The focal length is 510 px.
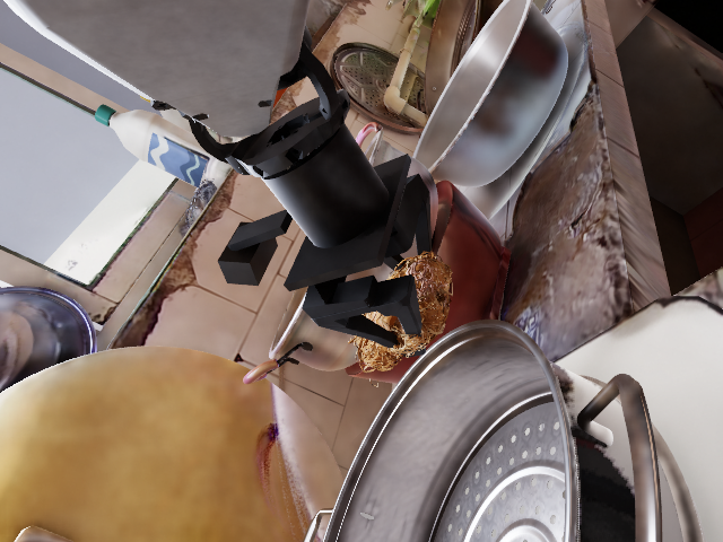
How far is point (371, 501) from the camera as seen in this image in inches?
17.90

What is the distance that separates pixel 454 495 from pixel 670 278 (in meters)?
1.073

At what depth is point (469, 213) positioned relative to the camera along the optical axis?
21.98 inches

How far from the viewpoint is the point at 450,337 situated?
0.394 m

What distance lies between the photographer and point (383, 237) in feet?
0.925

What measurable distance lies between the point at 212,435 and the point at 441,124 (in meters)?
0.617

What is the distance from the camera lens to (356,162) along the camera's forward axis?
28.6cm

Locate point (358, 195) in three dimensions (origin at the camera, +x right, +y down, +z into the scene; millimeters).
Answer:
(-2, -42, 288)

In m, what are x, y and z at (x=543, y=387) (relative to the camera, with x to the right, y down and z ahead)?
(0.142, 0.091, 0.401)

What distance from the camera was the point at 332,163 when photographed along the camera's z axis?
275 mm

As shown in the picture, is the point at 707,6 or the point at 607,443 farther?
the point at 707,6

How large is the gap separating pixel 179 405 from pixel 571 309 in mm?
420

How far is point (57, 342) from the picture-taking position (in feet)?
2.083

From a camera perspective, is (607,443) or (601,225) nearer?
(607,443)

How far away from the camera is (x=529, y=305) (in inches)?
19.58

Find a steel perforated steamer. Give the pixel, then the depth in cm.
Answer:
[617,444], 25.0 cm

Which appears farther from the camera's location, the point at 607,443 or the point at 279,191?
the point at 279,191

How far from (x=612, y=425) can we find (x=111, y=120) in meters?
0.872
